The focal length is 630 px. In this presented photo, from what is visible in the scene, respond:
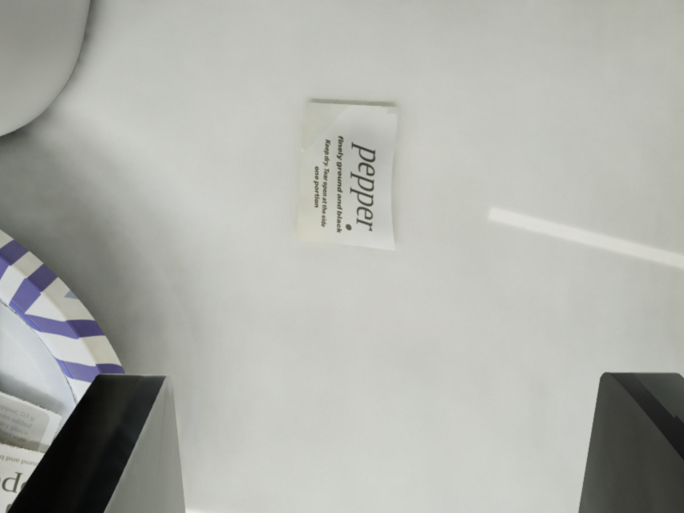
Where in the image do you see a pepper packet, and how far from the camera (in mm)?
(347, 147), 172 mm

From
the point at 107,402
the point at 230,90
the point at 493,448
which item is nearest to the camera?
the point at 107,402

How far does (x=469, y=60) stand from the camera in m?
0.17

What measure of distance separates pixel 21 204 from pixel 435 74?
119 millimetres

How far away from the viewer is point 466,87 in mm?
172

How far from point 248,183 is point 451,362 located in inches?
3.08

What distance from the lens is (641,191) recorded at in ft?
0.58

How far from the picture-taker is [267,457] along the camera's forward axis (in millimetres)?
190

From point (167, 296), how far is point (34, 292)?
0.04 m

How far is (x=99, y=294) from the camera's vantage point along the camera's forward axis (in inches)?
7.05

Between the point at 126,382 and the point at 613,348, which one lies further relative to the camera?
the point at 613,348

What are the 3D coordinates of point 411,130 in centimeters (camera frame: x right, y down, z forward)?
(1.9, -3.5, 17.3)

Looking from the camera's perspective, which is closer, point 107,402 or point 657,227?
point 107,402

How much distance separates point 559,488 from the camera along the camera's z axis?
194mm

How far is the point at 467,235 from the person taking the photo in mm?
179

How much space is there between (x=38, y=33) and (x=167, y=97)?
0.04 meters

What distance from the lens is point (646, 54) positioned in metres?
0.17

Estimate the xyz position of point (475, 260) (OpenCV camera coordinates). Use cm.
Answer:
(3.8, 0.1, 18.1)
